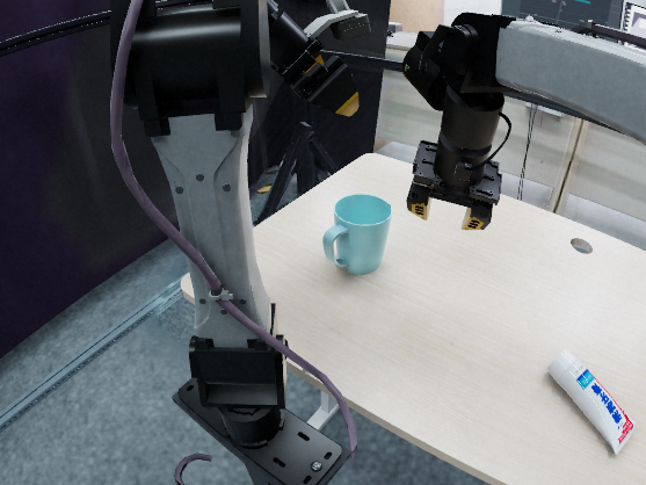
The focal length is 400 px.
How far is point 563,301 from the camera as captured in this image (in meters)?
0.572

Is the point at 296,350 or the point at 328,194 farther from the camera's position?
the point at 328,194

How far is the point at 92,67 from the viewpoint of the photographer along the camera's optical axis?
3.862 feet

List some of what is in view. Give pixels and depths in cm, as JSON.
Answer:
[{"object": "white toothpaste tube", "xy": [561, 366], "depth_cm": 43.5}, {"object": "teal mug", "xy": [364, 227], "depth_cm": 56.8}]

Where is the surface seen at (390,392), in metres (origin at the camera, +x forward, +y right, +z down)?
(0.462, 0.082, 0.181)

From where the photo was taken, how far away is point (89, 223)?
4.527ft

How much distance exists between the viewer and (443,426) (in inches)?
16.57

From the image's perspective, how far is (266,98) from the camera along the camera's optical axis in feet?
7.077

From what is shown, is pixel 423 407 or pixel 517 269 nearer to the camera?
pixel 423 407

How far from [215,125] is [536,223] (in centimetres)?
72.1

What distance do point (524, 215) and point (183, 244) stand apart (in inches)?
28.66

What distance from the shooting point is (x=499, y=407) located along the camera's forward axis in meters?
0.434

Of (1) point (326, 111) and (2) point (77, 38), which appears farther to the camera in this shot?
(1) point (326, 111)

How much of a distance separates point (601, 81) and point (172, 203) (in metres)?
1.712

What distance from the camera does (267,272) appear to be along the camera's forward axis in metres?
0.640

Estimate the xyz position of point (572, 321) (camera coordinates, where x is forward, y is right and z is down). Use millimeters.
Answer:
(536, 387, 123)

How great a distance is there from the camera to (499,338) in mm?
522

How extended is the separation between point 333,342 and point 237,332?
23.4 centimetres
